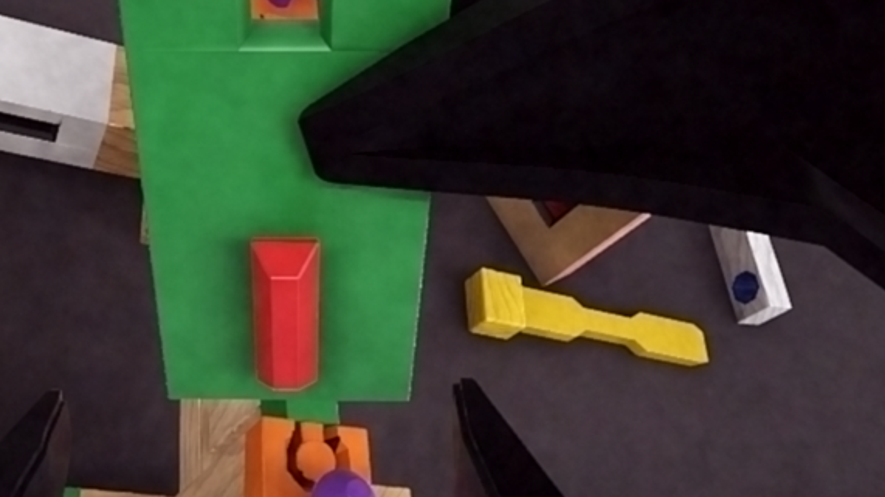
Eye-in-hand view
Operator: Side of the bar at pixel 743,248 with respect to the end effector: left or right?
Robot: Right
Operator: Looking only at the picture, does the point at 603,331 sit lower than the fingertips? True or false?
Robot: False
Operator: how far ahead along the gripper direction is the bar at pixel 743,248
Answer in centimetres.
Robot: Around 26.0 cm
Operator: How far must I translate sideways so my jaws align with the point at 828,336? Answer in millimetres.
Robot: Right 266 mm
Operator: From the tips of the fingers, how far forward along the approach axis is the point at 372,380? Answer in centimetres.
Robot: Around 1.0 cm
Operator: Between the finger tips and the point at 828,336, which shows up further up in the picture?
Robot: The point at 828,336
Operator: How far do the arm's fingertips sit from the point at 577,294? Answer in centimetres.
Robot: Around 30.2 cm
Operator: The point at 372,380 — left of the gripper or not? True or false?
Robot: False
